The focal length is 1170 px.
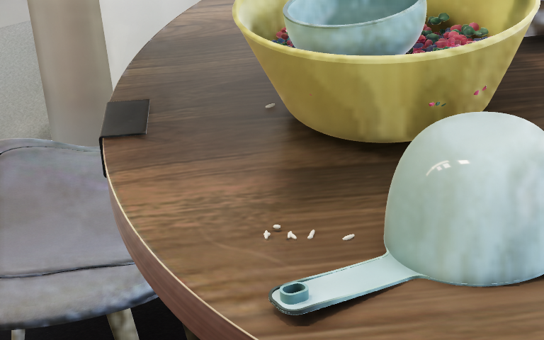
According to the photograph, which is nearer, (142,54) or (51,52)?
(142,54)

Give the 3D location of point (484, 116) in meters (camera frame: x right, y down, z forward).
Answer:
(0.100, -0.025, 0.552)

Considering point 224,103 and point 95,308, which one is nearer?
point 224,103

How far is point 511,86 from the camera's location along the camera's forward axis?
0.71 meters

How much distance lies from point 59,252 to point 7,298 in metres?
0.11

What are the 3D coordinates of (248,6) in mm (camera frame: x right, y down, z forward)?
(-14, -97, 698)

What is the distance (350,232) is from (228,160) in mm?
107

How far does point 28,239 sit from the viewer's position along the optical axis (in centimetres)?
177.7

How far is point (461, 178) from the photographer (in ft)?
1.70

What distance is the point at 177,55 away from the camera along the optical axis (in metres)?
0.80

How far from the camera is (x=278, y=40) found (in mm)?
712

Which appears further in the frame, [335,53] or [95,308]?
[95,308]

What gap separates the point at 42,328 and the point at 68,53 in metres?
0.57

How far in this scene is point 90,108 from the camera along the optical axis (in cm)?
244.2

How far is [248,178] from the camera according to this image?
0.63 m

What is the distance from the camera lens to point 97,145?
8.145 feet

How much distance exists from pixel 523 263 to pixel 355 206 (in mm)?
106
